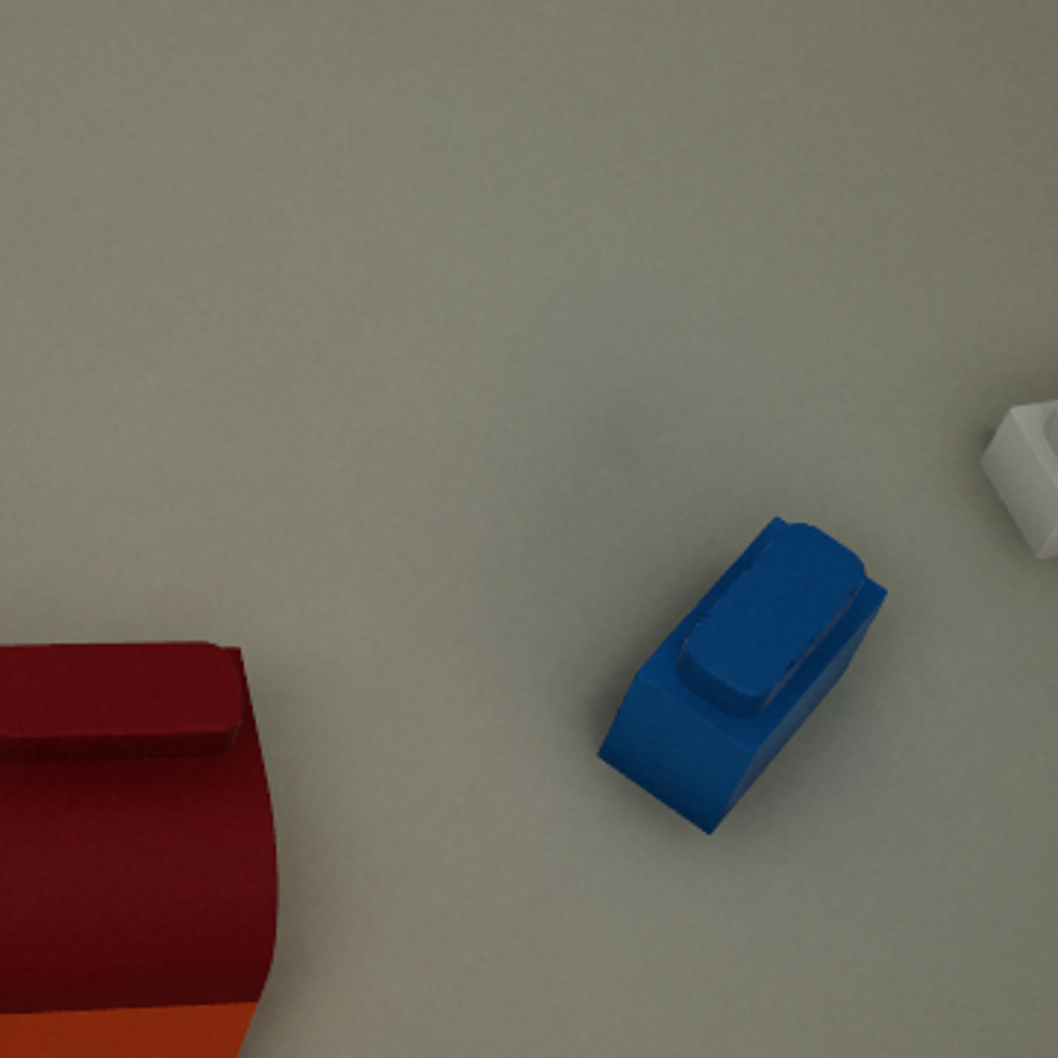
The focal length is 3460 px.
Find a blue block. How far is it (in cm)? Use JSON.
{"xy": [771, 677], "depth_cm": 36.9}
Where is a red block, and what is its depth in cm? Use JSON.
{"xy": [51, 841], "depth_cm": 32.8}
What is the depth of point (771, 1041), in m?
0.36
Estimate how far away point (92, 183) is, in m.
0.42
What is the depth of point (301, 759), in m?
0.38
